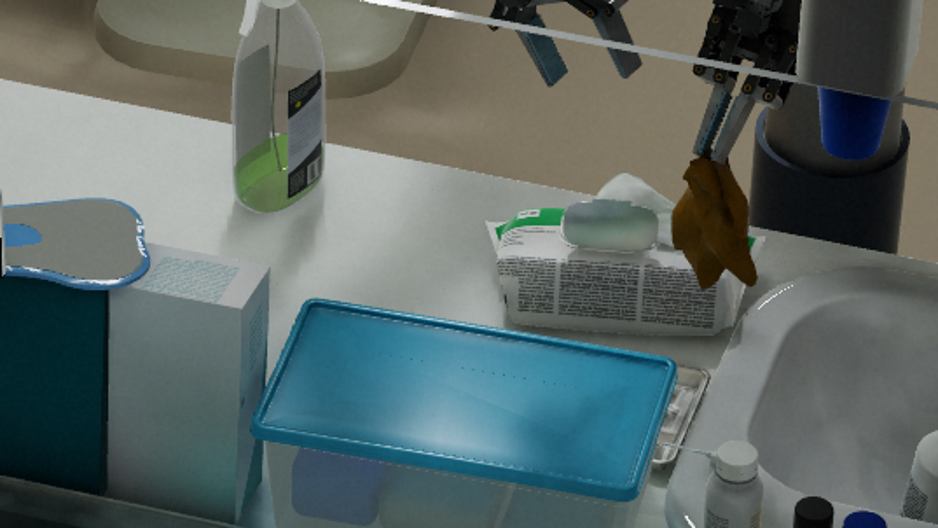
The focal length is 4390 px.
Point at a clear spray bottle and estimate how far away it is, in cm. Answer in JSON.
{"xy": [268, 184], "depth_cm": 417.3}
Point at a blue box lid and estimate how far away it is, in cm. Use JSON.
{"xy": [365, 406], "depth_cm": 378.0}
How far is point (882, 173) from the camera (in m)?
4.394
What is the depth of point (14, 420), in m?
3.833
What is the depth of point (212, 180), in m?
4.246
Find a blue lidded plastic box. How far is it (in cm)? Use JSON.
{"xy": [409, 499], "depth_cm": 377.3}
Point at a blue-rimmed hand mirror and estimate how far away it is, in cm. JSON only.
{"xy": [68, 256], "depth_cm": 374.6}
